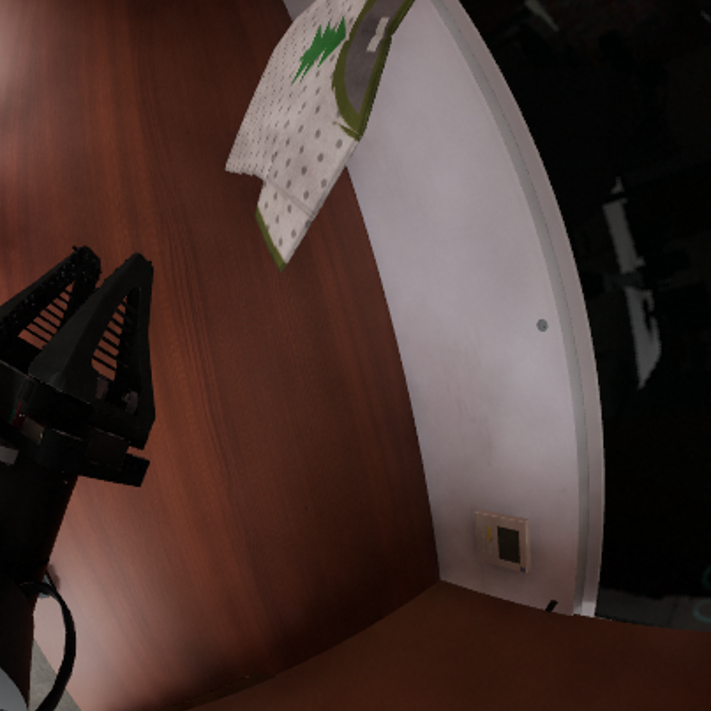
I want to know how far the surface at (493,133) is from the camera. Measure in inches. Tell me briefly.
Maybe 21.0 inches.

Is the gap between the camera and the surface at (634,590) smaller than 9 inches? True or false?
false

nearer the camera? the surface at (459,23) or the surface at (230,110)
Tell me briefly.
Should be the surface at (459,23).

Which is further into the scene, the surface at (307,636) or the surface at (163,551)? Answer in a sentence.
The surface at (307,636) is farther.

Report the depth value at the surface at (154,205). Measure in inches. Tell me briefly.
Roughly 21.8 inches from the viewpoint.

